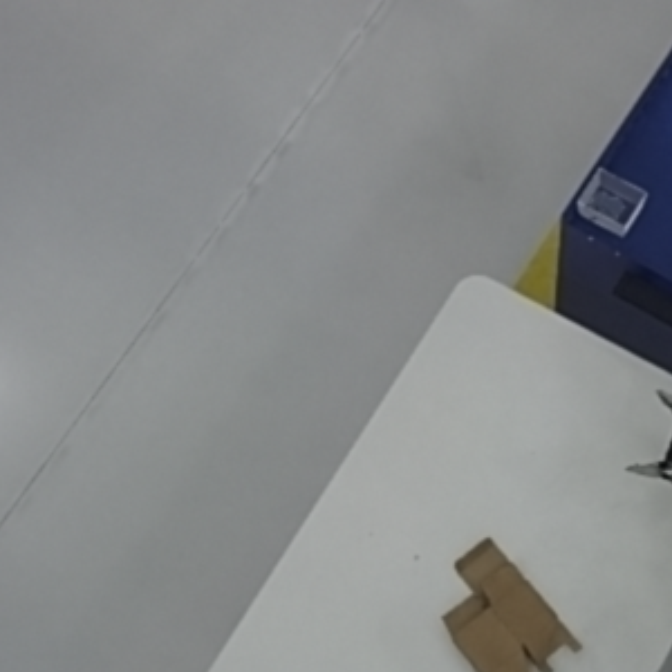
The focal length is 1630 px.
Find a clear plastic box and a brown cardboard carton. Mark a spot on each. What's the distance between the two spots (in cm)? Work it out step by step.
Clear plastic box: pixel (626, 196), depth ~ 259.9 cm
Brown cardboard carton: pixel (487, 648), depth ~ 247.8 cm
Offset in the image plane ~ 73.6 cm
Depth offset = 259.9 - 247.8 = 12.1 cm
Distance = sqrt(offset in the image plane**2 + depth offset**2) = sqrt(73.6**2 + 12.1**2) = 74.6 cm
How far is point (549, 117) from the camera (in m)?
3.631
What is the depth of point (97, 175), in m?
3.612
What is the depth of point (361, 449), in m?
2.626
